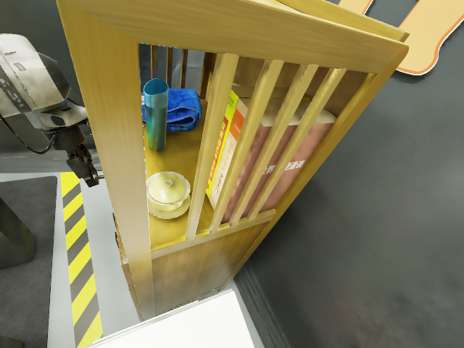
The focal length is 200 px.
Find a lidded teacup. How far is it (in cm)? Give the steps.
Pixel: (164, 206)
Edges: (152, 203), (181, 175)
Size in pixels = sqrt((181 - 152)**2 + (203 - 175)**2) = 40 px
Actual size ~ 9.3 cm
Depth = focal length * actual size / size in pixels = 200 * 9.3 / 40 = 46.5 cm
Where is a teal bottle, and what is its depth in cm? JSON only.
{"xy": [155, 125], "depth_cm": 55.9}
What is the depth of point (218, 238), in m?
0.52
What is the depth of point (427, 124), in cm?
51.3
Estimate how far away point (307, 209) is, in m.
0.84
